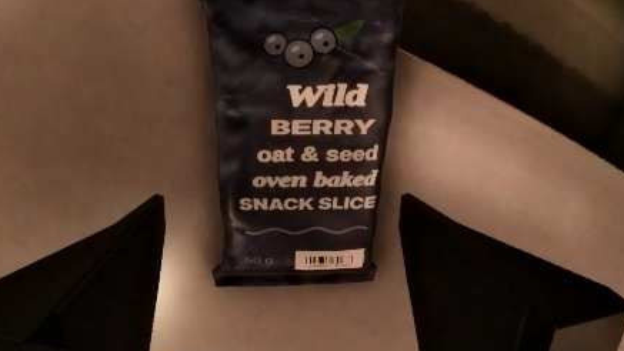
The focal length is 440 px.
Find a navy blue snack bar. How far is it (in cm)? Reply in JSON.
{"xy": [287, 34], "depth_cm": 13.2}
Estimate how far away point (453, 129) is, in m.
0.159
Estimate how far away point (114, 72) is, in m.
0.153
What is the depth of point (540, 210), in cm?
17.3
